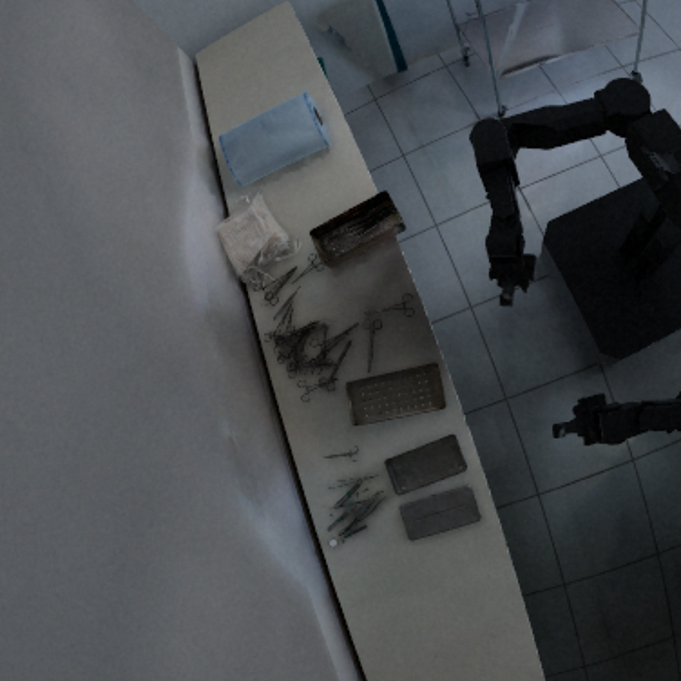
- For this image, is the camera closer to the perforated steel cassette lid near (404, 390) or not, when compared with pixel (515, 547)?
- Yes.
- From this vantage point, how far off is the grey metal tray lid near (462, 513) (centimetres)? Spell it out.
- One hundred fourteen centimetres.
- Between the grey metal tray lid near (462, 513) and the perforated steel cassette lid near (404, 390), how far is it (centimetres)? Spell it out.
- Thirty-six centimetres.
